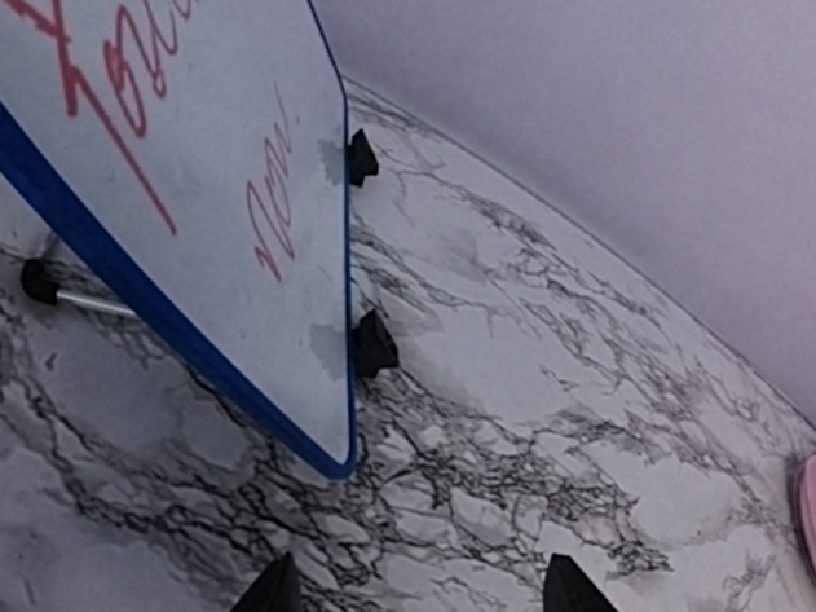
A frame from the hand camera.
How far off is the whiteboard stand at <38, 287> from whoever took this picture?
Around 17.8 cm
Left or right of the gripper: the whiteboard at <51, 47>?
Left
how do i move the hand so it points straight at the whiteboard stand at <38, 287>, left/right and up/down
Left 16.1 cm, then up 2.4 cm
With 6.7 cm more along my pointing direction, would I still be short of the spot at <172, 361>?
Yep
Looking at the image, how far left or right of the fingertips is the spot at <323, 547>?
Left 3.9 cm
